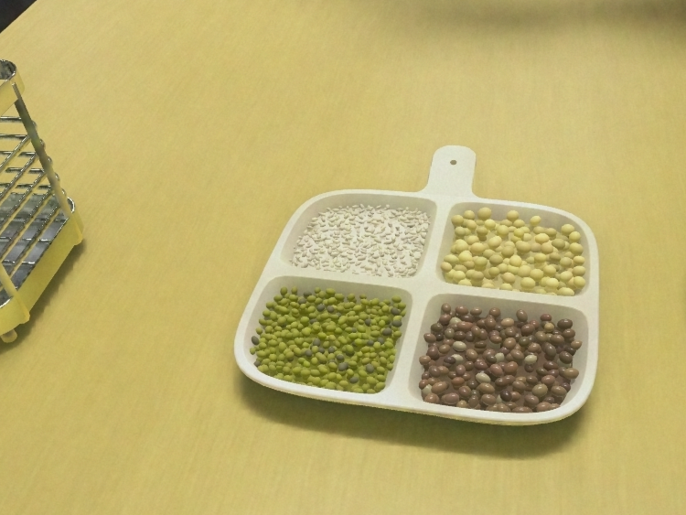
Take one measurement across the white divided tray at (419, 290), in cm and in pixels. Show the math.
Actual span ≈ 16.1 cm
Edges: (270, 255), (599, 302)
Apparent span = √((599 − 270)² + (302 − 255)²) = 332 px
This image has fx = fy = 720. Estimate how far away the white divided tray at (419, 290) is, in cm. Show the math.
Distance from the camera = focal length × actual span ÷ apparent span = 720 × 16.1 ÷ 332 = 34.9 cm
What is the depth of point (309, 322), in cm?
34.3
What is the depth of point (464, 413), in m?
0.291
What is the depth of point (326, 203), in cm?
40.0
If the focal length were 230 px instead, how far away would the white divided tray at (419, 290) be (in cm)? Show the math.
Distance from the camera = focal length × actual span ÷ apparent span = 230 × 16.1 ÷ 332 = 11.2 cm
